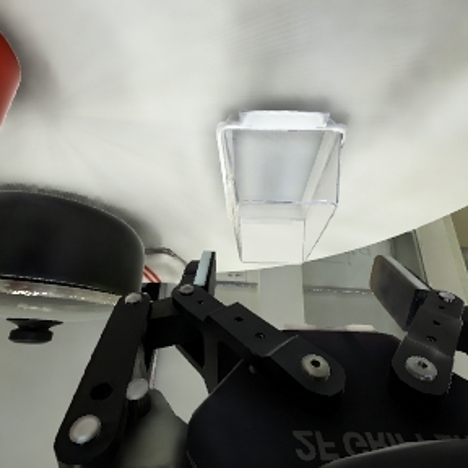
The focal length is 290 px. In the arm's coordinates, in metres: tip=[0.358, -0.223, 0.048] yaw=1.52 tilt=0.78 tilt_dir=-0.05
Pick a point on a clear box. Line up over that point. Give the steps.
Clear box: at (294, 187)
Where the gripper would land: (283, 123)
Offset right in the image ≈ 0.008 m
Offset up in the image ≈ -0.013 m
Image right, in the arm's axes = (cos(yaw), sin(yaw)) = (cos(1.52), sin(1.52)) = (0.051, 0.999)
Image up, in the arm's axes = (-sin(yaw), cos(yaw)) = (-0.999, 0.051)
Move = offset right · image right + offset up · image up = 0.008 · (0.051, 0.999) + (-0.013) · (-0.999, 0.051) = (0.013, 0.007) m
Goal = tip + move = (0.358, -0.223) + (0.013, 0.007) = (0.371, -0.216) m
Distance to move = √(0.013² + 0.007²) = 0.015 m
Already lined up (within 0.02 m)? 0.015 < 0.02, so yes
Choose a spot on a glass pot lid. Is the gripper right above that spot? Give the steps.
Glass pot lid: at (39, 304)
Where the gripper would land: (283, 123)
Offset right in the image ≈ -0.233 m
Offset up in the image ≈ -0.155 m
Image right, in the arm's axes = (cos(yaw), sin(yaw)) = (cos(1.52), sin(1.52)) = (0.051, 0.999)
Image up, in the arm's axes = (-sin(yaw), cos(yaw)) = (-0.999, 0.051)
Move = offset right · image right + offset up · image up = -0.233 · (0.051, 0.999) + (-0.155) · (-0.999, 0.051) = (0.143, -0.241) m
Goal = tip + move = (0.358, -0.223) + (0.143, -0.241) = (0.501, -0.464) m
Distance to move = √(0.143² + (-0.241)²) = 0.280 m
Lined up (within 0.02 m)? 0.280 ≥ 0.02, so no
